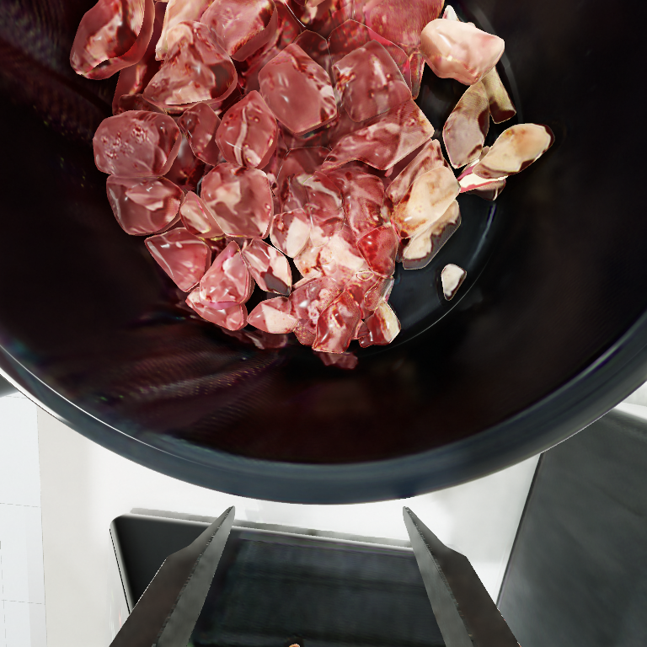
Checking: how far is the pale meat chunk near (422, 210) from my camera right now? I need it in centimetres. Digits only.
17

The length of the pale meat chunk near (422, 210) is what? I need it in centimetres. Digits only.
6

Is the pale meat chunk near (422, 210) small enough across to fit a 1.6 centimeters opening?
No.

